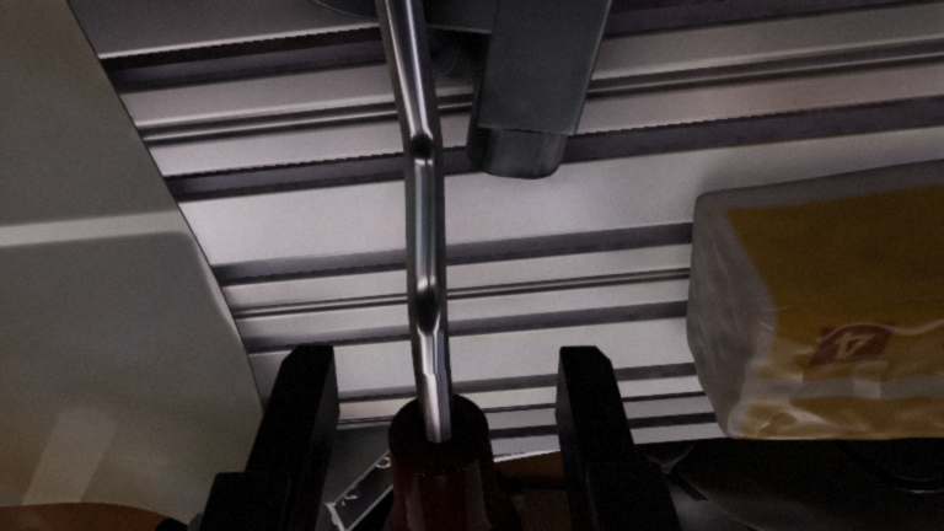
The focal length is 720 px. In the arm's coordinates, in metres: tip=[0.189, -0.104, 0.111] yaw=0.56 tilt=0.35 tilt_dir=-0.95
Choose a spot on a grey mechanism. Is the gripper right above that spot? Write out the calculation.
Grey mechanism: pixel (537, 87)
Going straight down, the gripper lands at: (450, 113)
Gap right in the image ≈ 0.021 m
Gap up in the image ≈ 0.022 m
Image right, in the arm's axes = (cos(yaw), sin(yaw)) = (cos(0.56), sin(0.56)) = (0.847, 0.531)
Image up, in the arm's axes = (-sin(yaw), cos(yaw)) = (-0.531, 0.847)
Move = gap right × image right + gap up × image up = 0.021 × (0.847, 0.531) + 0.022 × (-0.531, 0.847) = (0.006, 0.030) m
Target = tip + move = (0.189, -0.104) + (0.006, 0.030) = (0.195, -0.074) m
Length of the move = √(0.006² + 0.030²) = 0.031 m
Lined up (within 0.02 m)? 0.031 ≥ 0.02, so no
